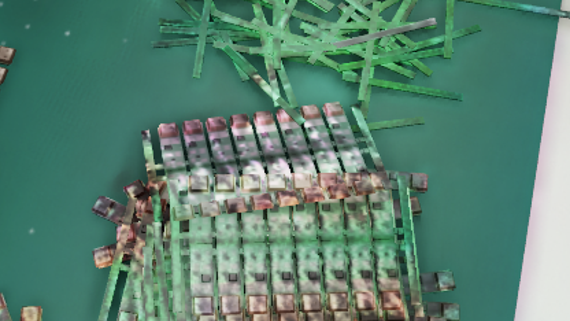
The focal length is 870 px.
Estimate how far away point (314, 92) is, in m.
0.45
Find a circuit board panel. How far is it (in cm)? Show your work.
Pixel: (345, 148)
Endpoints: (148, 175), (374, 144)
Size in the image = √((374 − 148)² + (175 − 144)²) = 228 px
Actual size ≈ 11.0 cm
Distance from the camera = focal length × actual size ÷ size in the image = 870 × 11.0 ÷ 228 = 42.0 cm
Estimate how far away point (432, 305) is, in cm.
40.3
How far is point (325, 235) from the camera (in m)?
0.40
